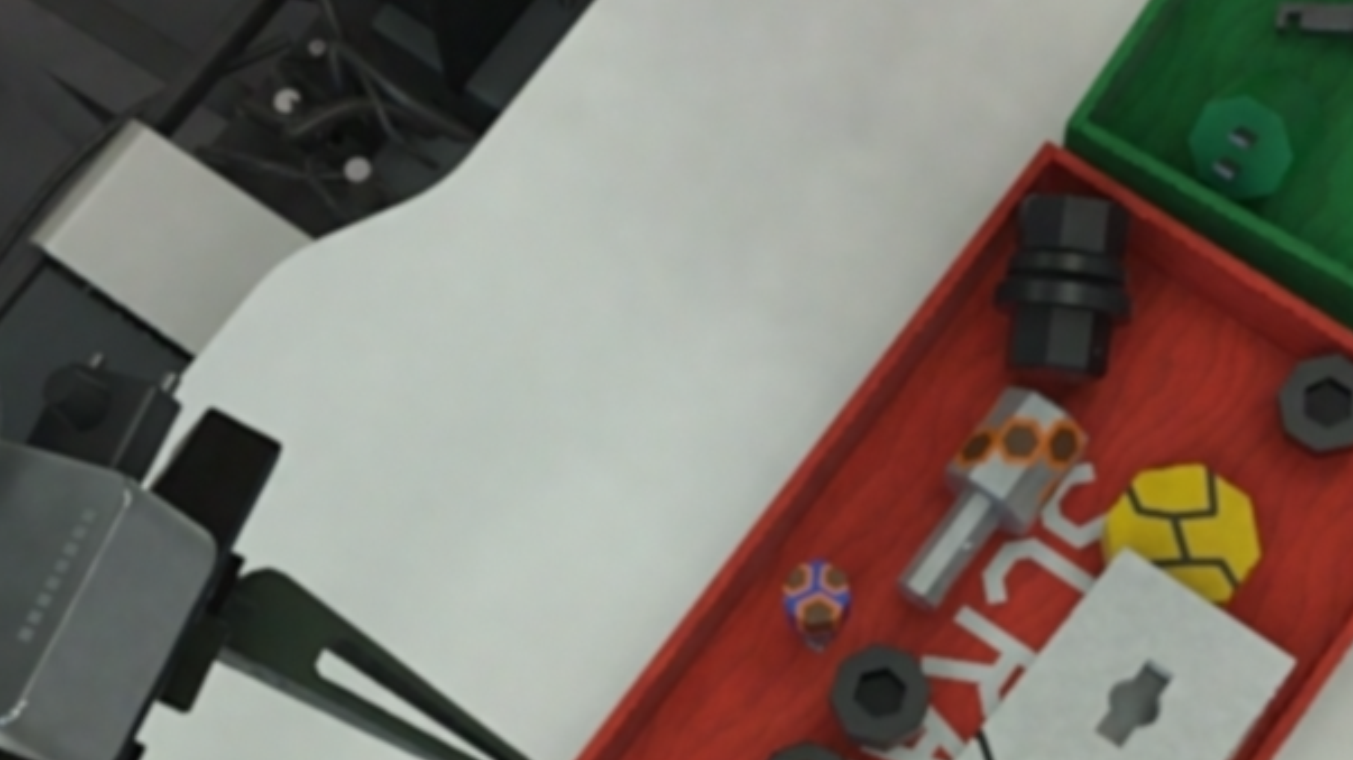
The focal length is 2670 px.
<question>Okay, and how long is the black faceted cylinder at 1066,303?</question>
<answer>5.0 cm.</answer>
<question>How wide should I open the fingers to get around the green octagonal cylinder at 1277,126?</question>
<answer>3.8 cm.</answer>
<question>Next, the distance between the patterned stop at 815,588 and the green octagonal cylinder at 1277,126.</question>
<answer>17.9 cm.</answer>
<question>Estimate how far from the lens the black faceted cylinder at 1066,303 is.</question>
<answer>70.1 cm.</answer>
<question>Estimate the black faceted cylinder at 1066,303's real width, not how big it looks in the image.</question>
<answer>3.5 cm.</answer>
